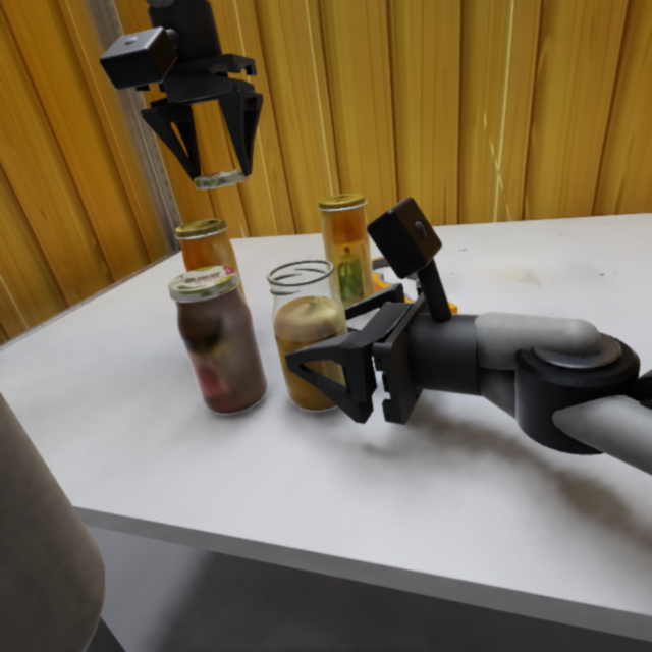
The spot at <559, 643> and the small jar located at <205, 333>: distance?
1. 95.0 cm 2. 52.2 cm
1.
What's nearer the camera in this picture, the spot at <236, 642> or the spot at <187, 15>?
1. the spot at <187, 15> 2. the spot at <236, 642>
1.
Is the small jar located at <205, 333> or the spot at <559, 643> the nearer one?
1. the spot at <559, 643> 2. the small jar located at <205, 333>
2.
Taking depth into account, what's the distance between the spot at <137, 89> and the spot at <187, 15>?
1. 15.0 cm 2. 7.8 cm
2.
